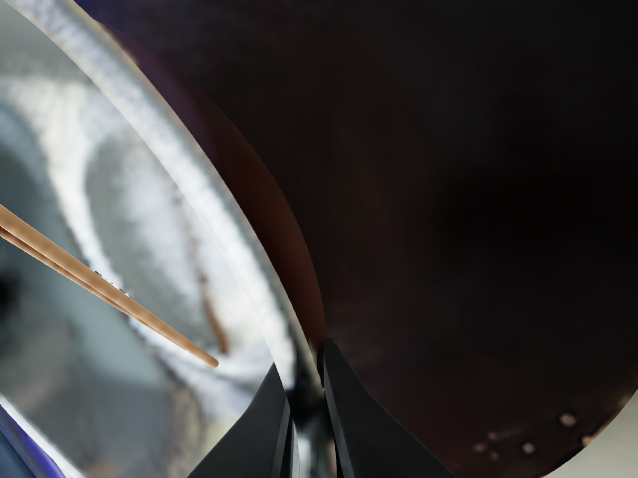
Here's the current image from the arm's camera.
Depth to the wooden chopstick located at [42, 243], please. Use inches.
5.8
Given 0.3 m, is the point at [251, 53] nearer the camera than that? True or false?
True.
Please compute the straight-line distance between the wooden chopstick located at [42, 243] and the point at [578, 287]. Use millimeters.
191
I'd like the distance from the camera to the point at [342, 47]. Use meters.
0.125
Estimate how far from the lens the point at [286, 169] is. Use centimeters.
15.4
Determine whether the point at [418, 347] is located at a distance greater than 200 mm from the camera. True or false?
False.
